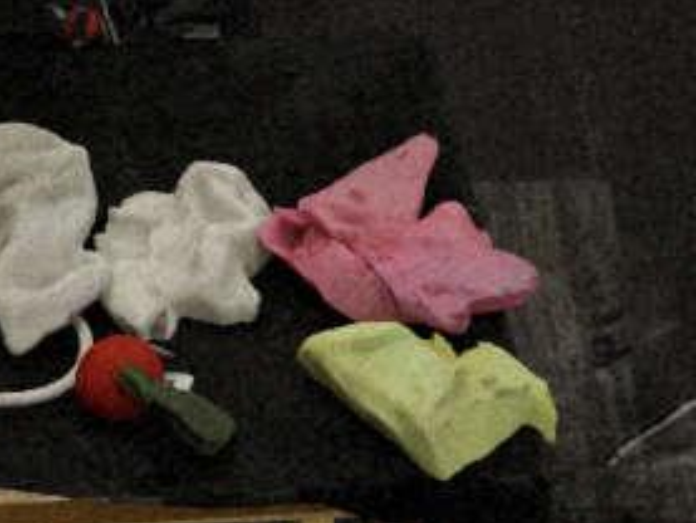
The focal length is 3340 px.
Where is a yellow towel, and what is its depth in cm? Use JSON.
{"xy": [493, 388], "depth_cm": 297.7}
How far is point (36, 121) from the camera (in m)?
3.279
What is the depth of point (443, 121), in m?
3.293
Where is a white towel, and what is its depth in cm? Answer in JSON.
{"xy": [209, 217], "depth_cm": 311.4}
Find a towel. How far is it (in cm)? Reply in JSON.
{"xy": [16, 275], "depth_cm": 302.6}
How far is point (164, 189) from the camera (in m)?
3.211
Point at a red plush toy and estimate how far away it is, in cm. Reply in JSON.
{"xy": [129, 365], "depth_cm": 295.5}
